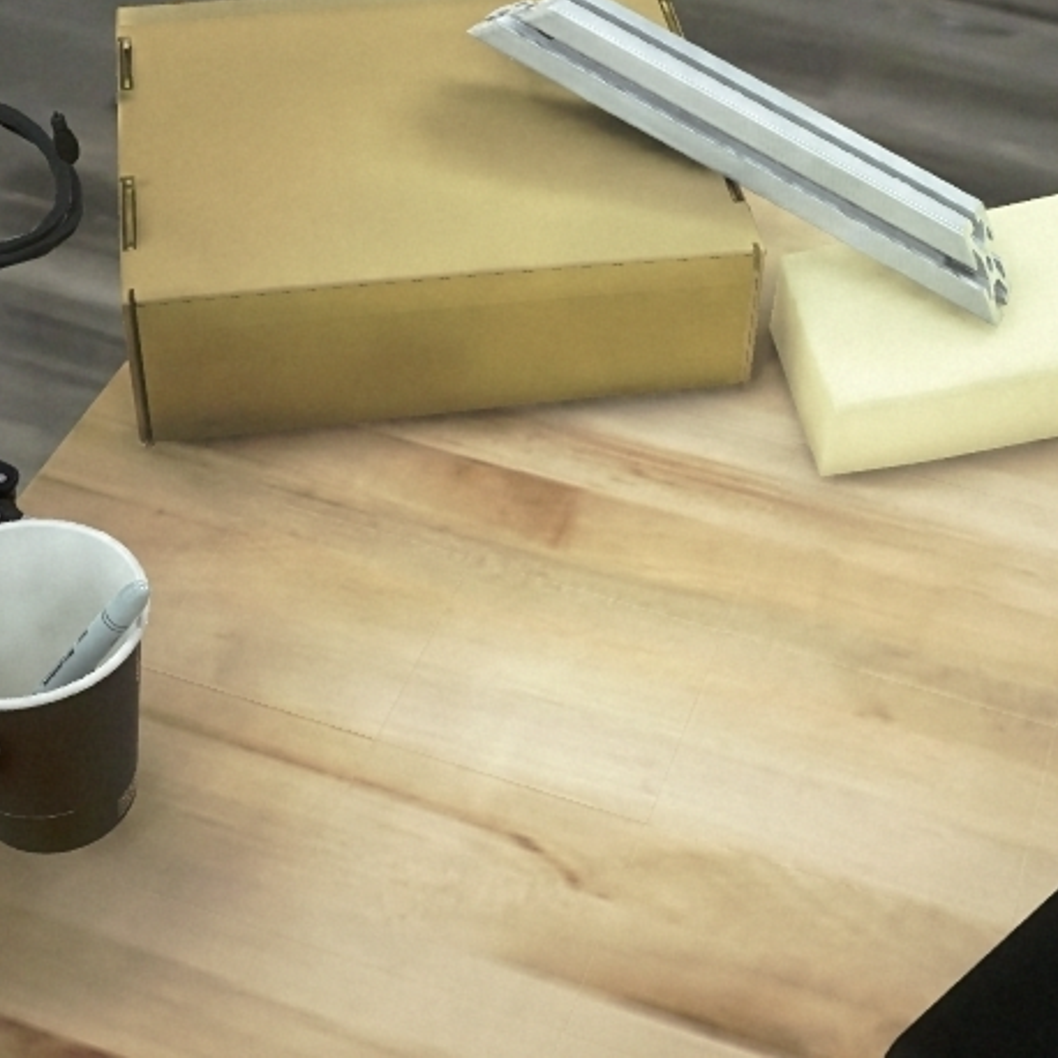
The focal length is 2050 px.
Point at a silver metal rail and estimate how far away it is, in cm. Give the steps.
Pixel: (744, 128)
Endpoints: (516, 2), (1009, 275)
Size in pixels = √((1009 − 516)² + (275 − 2)²) = 564 px
Real size ≈ 28.1 cm
Depth = focal length × real size ÷ size in pixels = 2050 × 28.1 ÷ 564 = 102.1 cm
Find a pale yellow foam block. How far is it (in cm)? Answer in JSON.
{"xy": [906, 361], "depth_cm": 98.1}
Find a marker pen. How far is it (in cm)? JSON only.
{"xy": [75, 668], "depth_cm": 73.7}
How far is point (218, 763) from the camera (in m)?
0.853
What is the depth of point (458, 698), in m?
0.884
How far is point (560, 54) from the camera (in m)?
1.026
